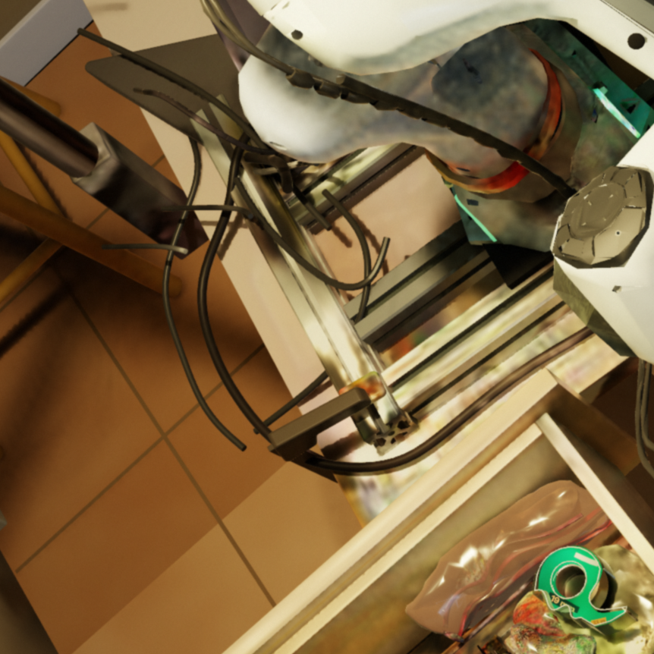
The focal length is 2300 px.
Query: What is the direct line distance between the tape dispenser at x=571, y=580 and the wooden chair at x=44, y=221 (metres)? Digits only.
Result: 1.27
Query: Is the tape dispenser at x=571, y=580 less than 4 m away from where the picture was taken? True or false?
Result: true
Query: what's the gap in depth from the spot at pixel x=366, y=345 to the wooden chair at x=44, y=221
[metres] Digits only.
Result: 0.94
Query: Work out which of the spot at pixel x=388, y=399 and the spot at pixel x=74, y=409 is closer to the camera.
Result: spot at pixel x=388, y=399
